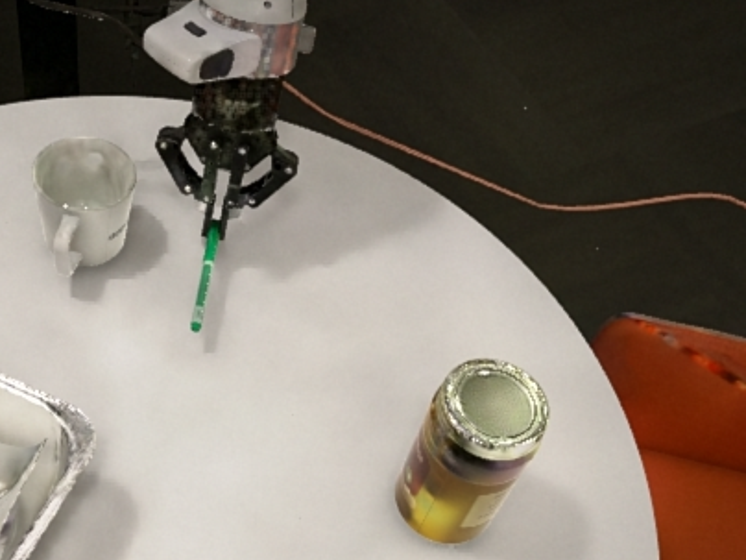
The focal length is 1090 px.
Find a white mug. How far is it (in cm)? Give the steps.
Pixel: (84, 196)
Edges: (75, 136), (102, 262)
Size in the image = √((102 − 75)² + (262 − 136)²) = 129 px
Actual size ≈ 11.8 cm
Distance = focal length × actual size ÷ size in the image = 1090 × 11.8 ÷ 129 = 99.7 cm
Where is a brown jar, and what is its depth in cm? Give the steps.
Pixel: (468, 483)
Edges: (408, 451), (503, 501)
Size in the image = √((503 − 408)² + (501 − 451)²) = 107 px
Actual size ≈ 8.5 cm
Distance = focal length × actual size ÷ size in the image = 1090 × 8.5 ÷ 107 = 86.6 cm
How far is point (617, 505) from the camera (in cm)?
96.6
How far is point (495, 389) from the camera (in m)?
0.82
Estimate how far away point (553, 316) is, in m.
1.08
